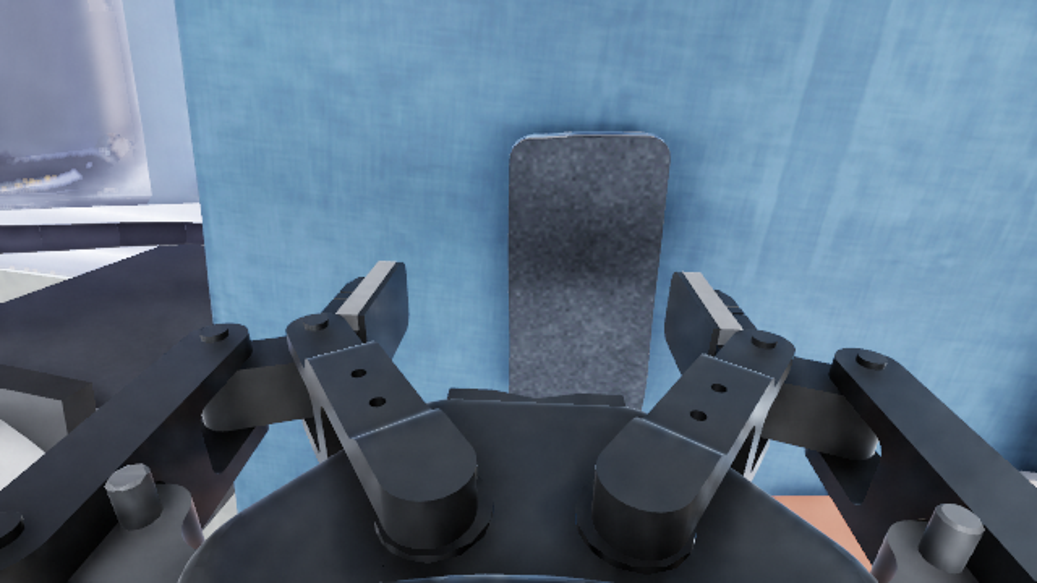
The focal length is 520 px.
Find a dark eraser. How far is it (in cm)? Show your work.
Position in the image: (590, 297)
Edges: (508, 257), (657, 273)
Span in the image = √((657 − 508)² + (273 − 257)²) = 150 px
Real span ≈ 5.3 cm
Distance from the camera = focal length × real span ÷ span in the image = 520 × 5.3 ÷ 150 = 18.4 cm
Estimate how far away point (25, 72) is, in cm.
29.3
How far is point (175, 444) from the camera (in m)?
0.083
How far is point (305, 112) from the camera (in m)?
0.198
